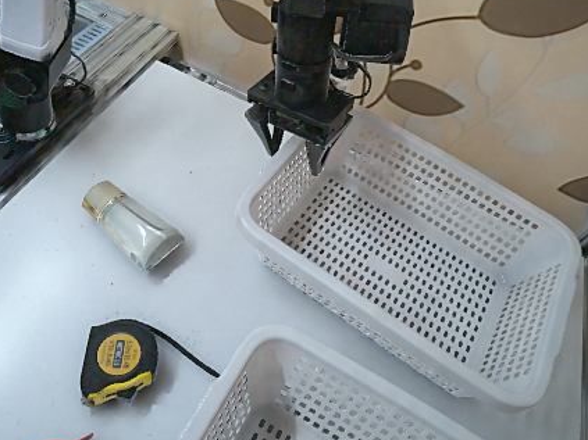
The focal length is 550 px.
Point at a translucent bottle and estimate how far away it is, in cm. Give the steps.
Position in the image: (123, 215)
Opposite edges: (110, 200), (165, 255)
Apparent size = √((165 − 110)² + (255 − 200)²) = 78 px
Physical size ≈ 9.0 cm
Depth = focal length × physical size / apparent size = 550 × 9.0 / 78 = 63.5 cm
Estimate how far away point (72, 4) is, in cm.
67.2
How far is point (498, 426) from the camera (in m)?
0.58
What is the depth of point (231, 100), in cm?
83.6
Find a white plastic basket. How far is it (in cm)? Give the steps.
Position in the image: (363, 314)
Opposite edges: (274, 154), (562, 346)
Apparent size = √((562 − 274)² + (346 − 154)²) = 346 px
Physical size ≈ 35.2 cm
Depth = focal length × physical size / apparent size = 550 × 35.2 / 346 = 56.0 cm
